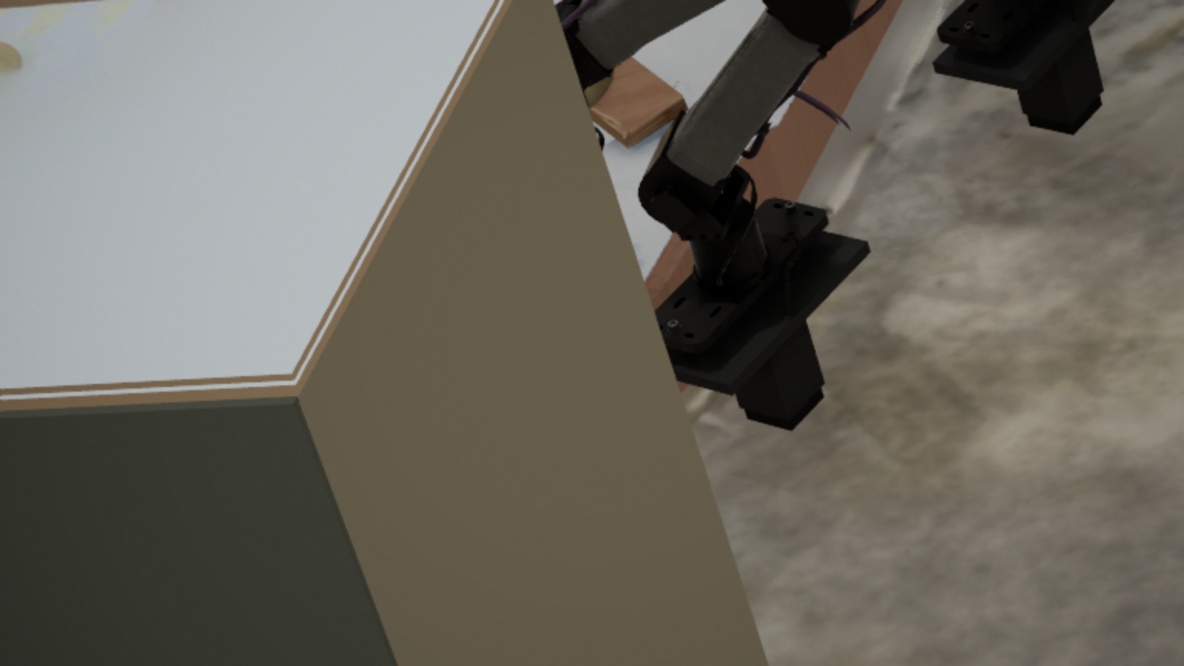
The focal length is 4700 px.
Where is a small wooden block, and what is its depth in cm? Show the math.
Position in the image: (634, 107)
Opposite edges: (613, 137), (659, 77)
Apparent size = √((659 − 613)² + (137 − 77)²) = 76 px
Real size ≈ 7.3 cm
Distance = focal length × real size / apparent size = 4700 × 7.3 / 76 = 451.4 cm
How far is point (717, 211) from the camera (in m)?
4.039
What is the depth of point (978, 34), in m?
4.285
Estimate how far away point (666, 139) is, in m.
4.012
